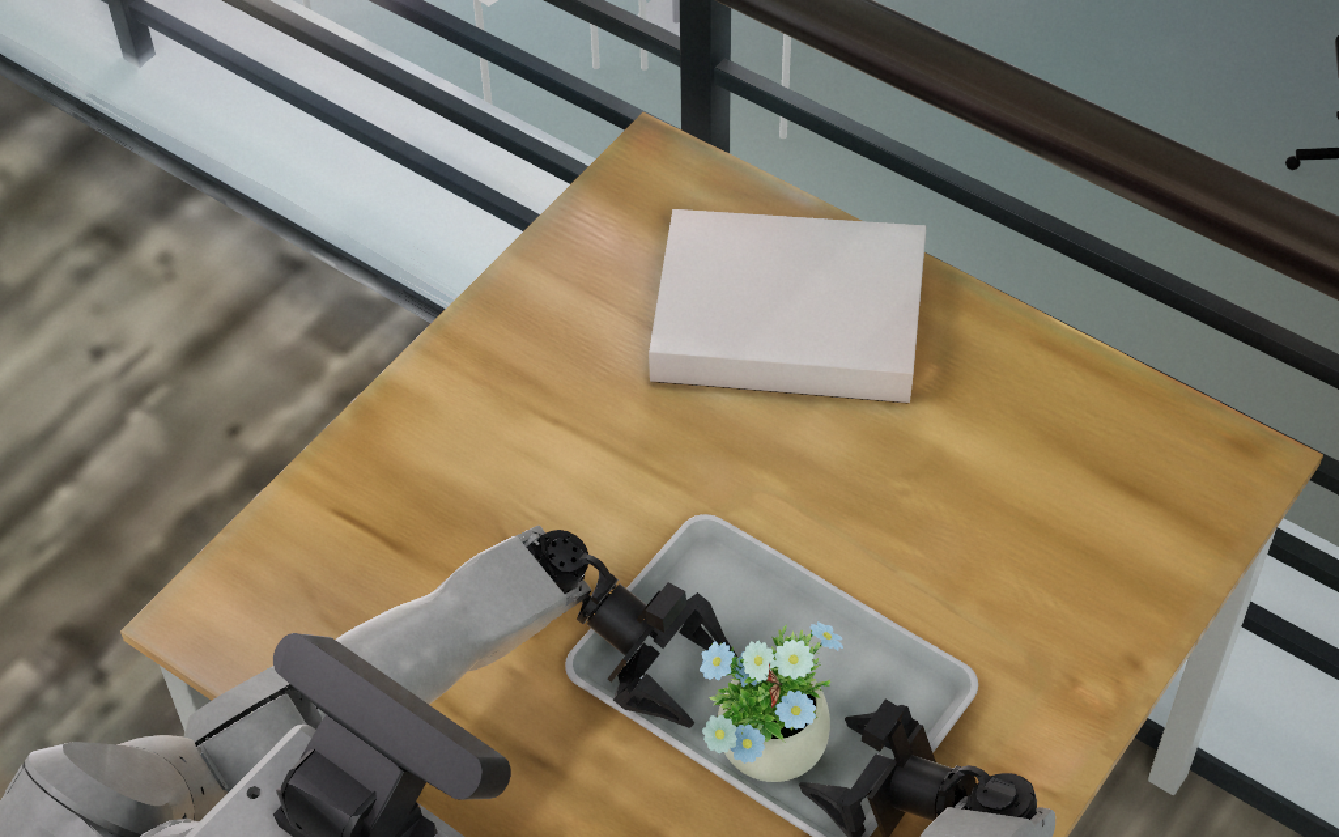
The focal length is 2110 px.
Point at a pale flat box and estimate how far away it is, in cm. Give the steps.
Location: (808, 288)
Edges: (659, 292), (919, 314)
Size in the image = sqrt((919 - 659)**2 + (314 - 292)**2) = 261 px
Actual size ~ 31.9 cm
Distance = focal length * actual size / size in the image = 2110 * 31.9 / 261 = 257.9 cm
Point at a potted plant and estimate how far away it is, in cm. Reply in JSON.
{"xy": [774, 739], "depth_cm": 218.3}
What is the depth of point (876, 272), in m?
2.617
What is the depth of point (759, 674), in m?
2.138
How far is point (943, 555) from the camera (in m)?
2.424
